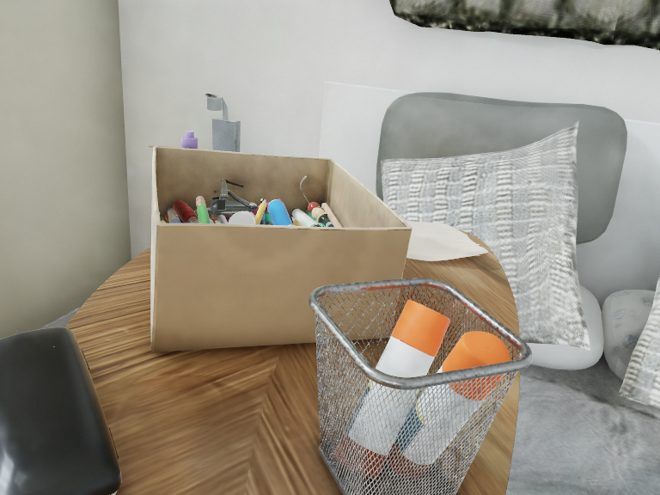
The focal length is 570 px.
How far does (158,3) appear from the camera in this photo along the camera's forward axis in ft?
6.567

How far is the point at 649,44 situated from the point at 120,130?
180.4 cm

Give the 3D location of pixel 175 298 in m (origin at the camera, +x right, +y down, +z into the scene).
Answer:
(-0.114, 0.038, 0.419)

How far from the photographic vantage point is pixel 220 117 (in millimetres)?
2043

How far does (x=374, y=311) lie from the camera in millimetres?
482

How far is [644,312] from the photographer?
138.6 centimetres

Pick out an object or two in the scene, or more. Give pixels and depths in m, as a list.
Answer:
- glasses (222, 204): 0.500 m
- mesh basket (346, 485): 0.334 m

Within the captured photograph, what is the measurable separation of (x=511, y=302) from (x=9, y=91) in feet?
5.616

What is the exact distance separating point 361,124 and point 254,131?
0.464 meters

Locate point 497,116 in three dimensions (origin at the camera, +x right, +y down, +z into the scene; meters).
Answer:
(0.421, -0.330, 1.427)

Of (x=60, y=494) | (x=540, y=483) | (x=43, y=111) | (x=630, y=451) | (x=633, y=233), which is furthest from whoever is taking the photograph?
(x=43, y=111)

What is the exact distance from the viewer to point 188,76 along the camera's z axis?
6.707 ft

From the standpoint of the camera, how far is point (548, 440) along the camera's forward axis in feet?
3.527

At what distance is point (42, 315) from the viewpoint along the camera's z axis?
2.041 m

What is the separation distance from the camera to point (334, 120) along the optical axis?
1745 mm

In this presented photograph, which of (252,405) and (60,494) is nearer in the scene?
(60,494)

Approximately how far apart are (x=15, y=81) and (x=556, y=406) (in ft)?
5.773

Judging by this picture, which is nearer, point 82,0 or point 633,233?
point 633,233
